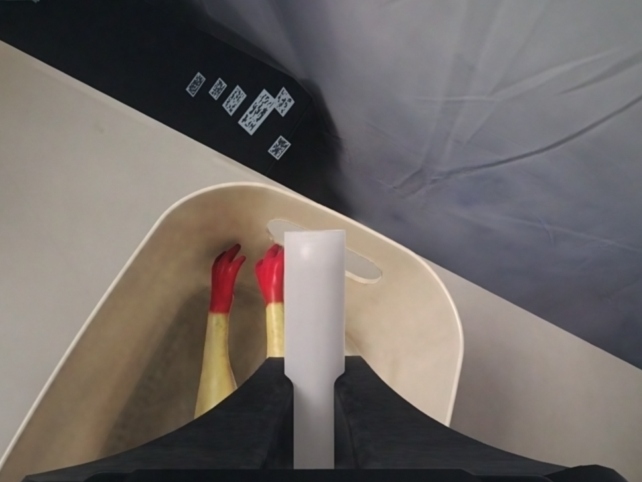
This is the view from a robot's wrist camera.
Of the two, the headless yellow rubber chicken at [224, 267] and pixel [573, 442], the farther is pixel [573, 442].
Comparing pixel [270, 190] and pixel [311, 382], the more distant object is pixel [270, 190].
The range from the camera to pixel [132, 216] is 17.3 inches.
